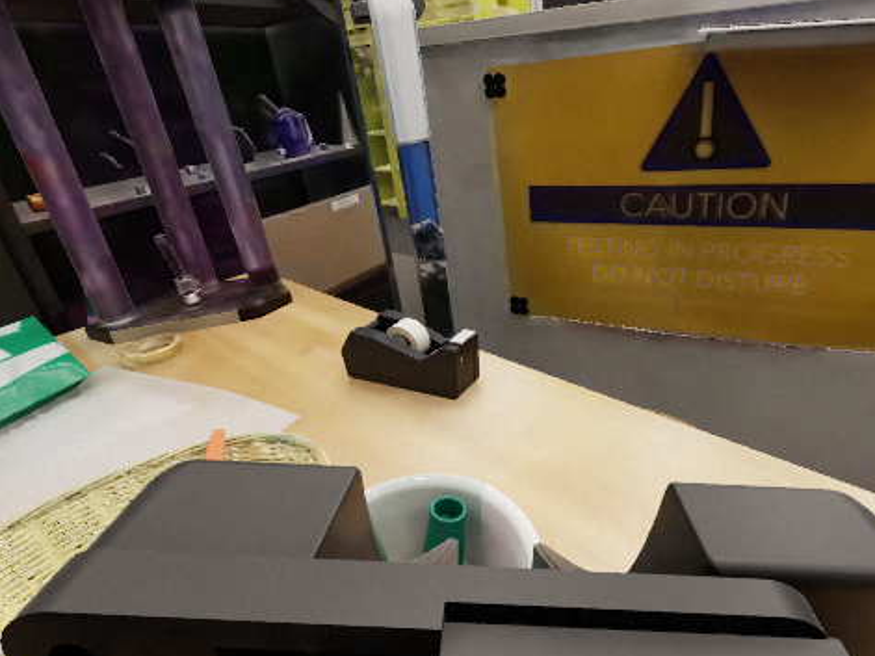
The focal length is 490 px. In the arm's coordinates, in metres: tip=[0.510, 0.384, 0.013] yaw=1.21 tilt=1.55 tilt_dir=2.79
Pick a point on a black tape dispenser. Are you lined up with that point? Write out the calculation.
Black tape dispenser: at (452, 365)
Going straight down, the gripper lands at: (499, 589)
Gap right in the picture ≈ -0.058 m
Gap up in the picture ≈ 0.285 m
Picture right, in the arm's axes = (cos(yaw), sin(yaw)) = (cos(1.21), sin(1.21)) = (0.353, 0.936)
Picture up, in the arm's axes = (-sin(yaw), cos(yaw)) = (-0.936, 0.353)
Move = gap right × picture right + gap up × picture up = -0.058 × (0.353, 0.936) + 0.285 × (-0.936, 0.353) = (-0.287, 0.046) m
Goal = tip + move = (0.510, 0.384) + (-0.287, 0.046) = (0.223, 0.430) m
Length of the move = √((-0.287)² + 0.046²) = 0.291 m
Lined up (within 0.02 m)? 0.291 ≥ 0.02, so no
